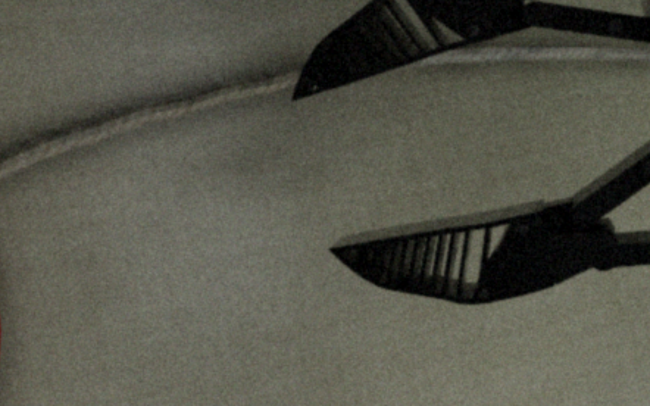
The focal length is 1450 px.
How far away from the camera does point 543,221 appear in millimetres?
425

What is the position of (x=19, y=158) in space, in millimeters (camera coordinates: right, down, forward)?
(-92, -14, 434)

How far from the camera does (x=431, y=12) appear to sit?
0.416 meters

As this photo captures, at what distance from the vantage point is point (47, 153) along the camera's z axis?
0.441 metres

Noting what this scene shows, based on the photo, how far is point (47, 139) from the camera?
0.443 meters

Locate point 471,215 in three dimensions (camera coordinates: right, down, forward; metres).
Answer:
(0.044, 0.004, 0.443)

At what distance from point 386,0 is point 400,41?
1.3cm

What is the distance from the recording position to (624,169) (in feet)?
1.357

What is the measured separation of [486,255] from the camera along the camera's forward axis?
42.1 centimetres

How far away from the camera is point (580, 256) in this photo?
41.7cm

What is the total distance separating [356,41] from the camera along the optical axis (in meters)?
0.423

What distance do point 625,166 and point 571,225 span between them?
0.91 inches

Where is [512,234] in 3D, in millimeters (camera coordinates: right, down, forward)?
(54, 9, 419)

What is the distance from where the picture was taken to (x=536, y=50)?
589 mm
